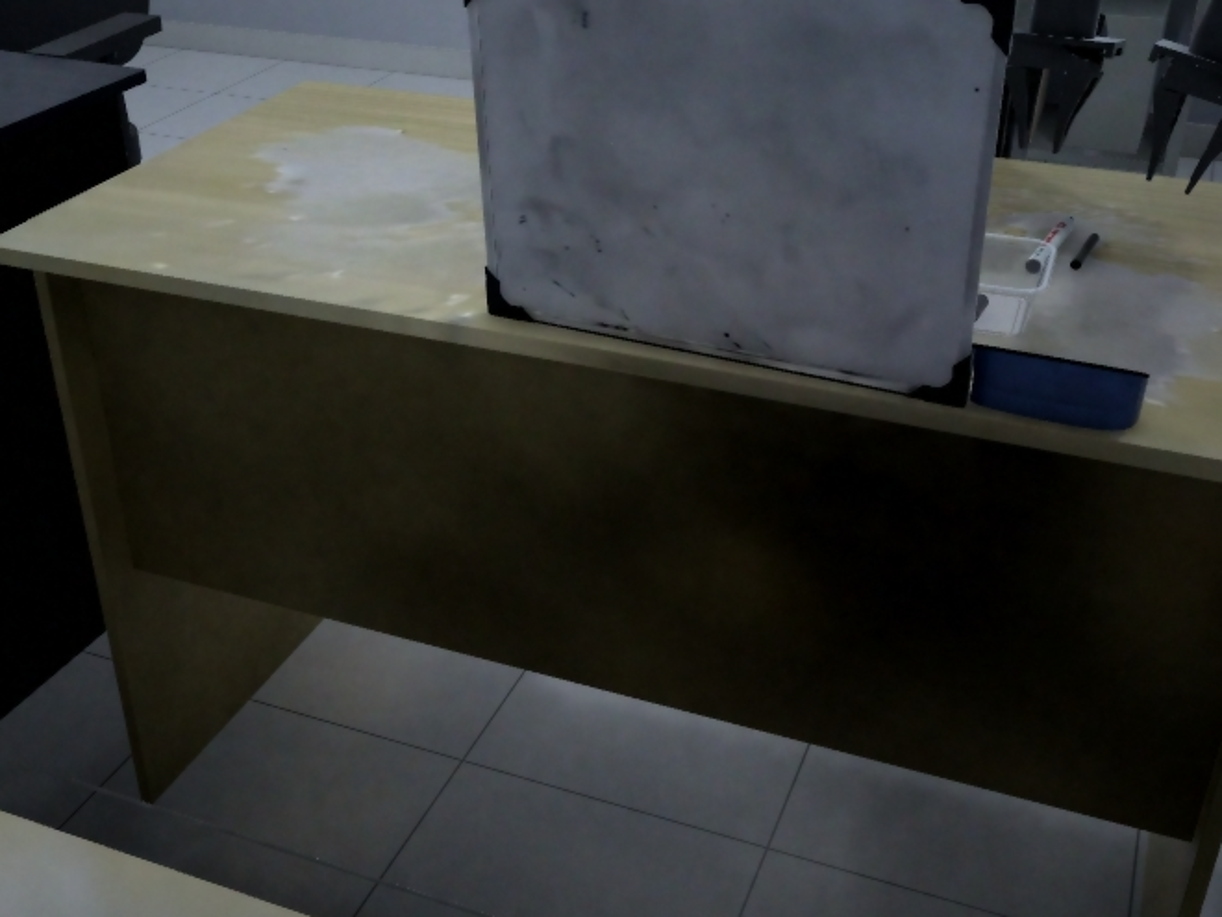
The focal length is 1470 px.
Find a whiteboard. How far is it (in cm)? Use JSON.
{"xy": [863, 175], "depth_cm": 104.7}
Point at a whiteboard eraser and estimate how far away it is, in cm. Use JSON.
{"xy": [1091, 408], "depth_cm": 106.1}
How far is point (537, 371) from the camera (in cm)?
132.7
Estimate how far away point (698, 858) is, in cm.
172.1
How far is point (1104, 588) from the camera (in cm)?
120.4
